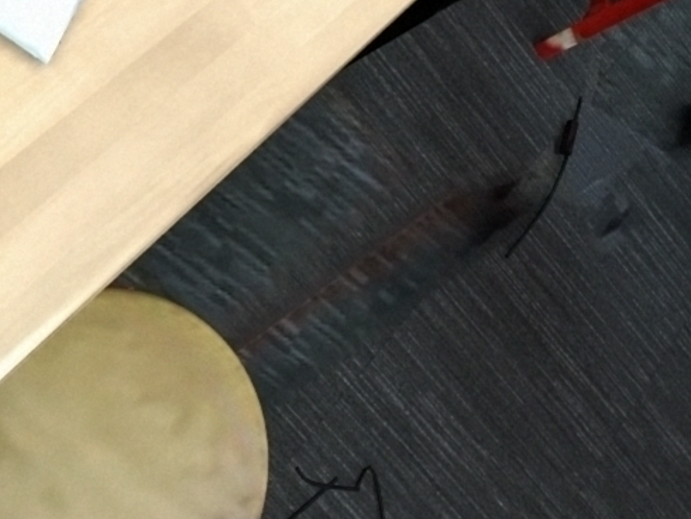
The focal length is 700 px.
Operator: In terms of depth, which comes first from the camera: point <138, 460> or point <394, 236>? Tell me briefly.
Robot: Point <138, 460> is closer.
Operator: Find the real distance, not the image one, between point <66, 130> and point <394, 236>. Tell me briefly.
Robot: Roughly 131.1 cm.
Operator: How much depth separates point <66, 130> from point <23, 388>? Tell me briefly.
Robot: About 26.3 cm further away.
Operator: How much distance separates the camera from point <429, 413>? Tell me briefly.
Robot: 164.0 cm, roughly.
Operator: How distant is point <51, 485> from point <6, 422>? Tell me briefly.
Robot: ~7.0 cm
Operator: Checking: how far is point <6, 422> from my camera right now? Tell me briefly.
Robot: Around 58.9 cm.
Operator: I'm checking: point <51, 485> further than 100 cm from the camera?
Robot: nope
